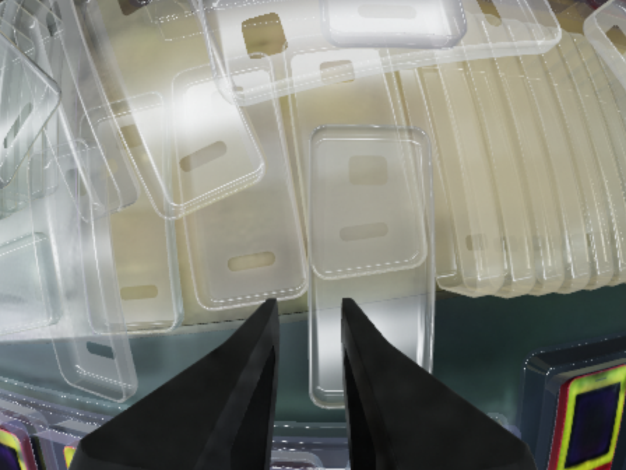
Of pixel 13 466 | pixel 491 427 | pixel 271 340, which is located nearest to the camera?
pixel 491 427

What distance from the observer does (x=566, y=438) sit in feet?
0.513

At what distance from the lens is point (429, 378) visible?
60mm

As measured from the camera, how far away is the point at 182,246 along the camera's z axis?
0.182m

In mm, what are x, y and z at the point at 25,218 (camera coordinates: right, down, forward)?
(-179, -12, 184)

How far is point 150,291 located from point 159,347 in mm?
30

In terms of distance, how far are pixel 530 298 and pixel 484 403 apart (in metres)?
0.062

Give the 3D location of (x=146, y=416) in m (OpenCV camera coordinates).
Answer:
(-0.026, 0.027, 0.048)

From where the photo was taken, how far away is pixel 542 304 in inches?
6.91

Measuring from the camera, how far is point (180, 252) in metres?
0.182

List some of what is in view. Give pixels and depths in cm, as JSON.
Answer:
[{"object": "flat clear case", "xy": [147, 44], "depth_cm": 14.3}]

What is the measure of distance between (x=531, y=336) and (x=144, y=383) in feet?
0.702

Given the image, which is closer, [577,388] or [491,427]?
[491,427]

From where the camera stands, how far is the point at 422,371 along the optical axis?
63 millimetres

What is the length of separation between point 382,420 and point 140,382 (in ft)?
0.573

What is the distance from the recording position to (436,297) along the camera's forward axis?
17.8 cm

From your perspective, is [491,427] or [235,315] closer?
[491,427]

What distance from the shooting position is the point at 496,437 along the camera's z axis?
4.2cm
